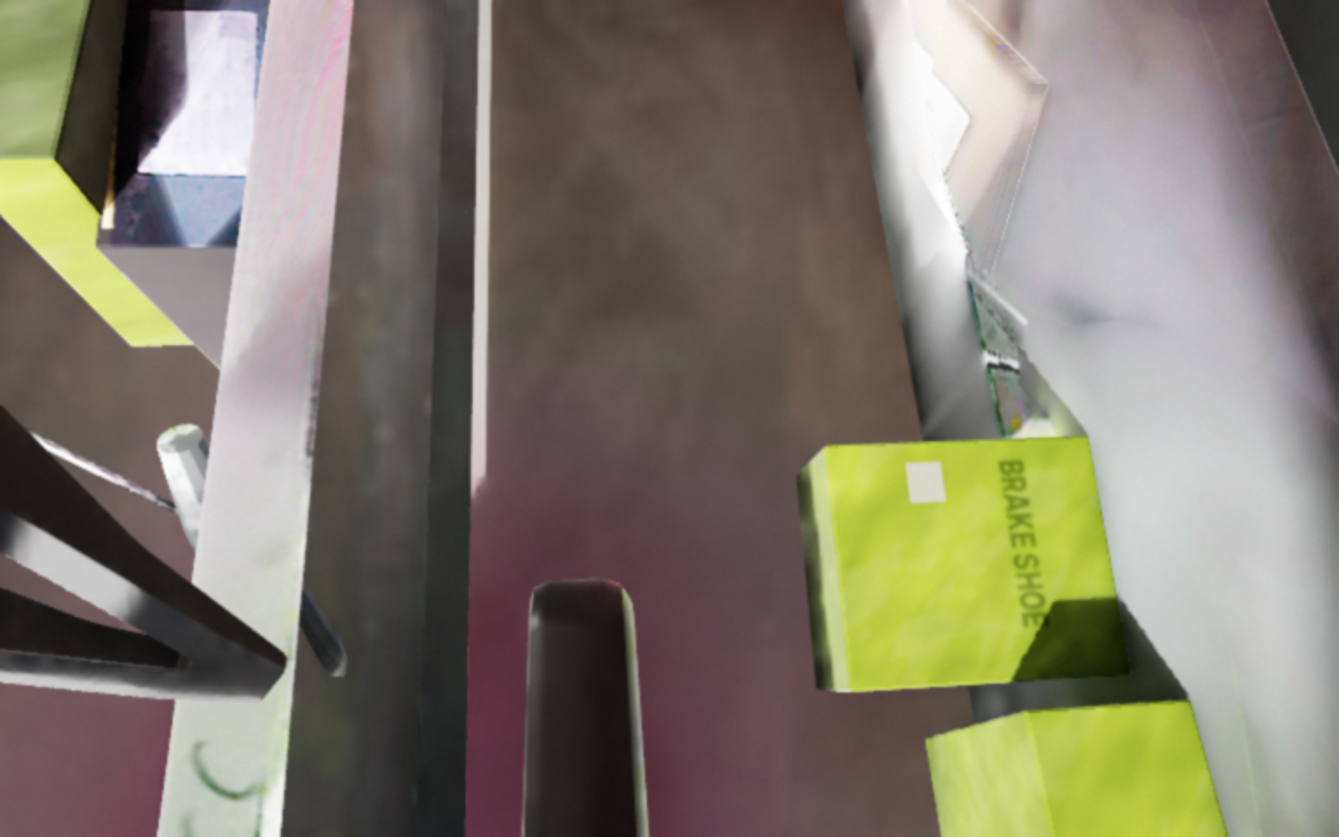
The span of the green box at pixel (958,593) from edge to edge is 15.1 cm.
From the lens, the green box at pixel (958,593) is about 45.8 cm away.
